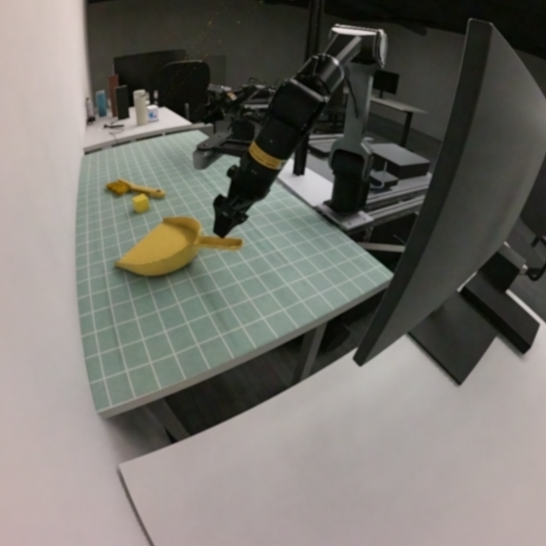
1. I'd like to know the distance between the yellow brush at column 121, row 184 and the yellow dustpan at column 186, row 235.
approx. 37.9 centimetres
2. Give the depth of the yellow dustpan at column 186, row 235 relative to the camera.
approx. 61.1 centimetres
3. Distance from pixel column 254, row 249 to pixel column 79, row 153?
approx. 101.3 centimetres
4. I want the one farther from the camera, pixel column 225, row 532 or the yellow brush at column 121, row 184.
the yellow brush at column 121, row 184
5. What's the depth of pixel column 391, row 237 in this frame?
approx. 120.2 centimetres
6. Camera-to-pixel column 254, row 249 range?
approx. 59.7 centimetres
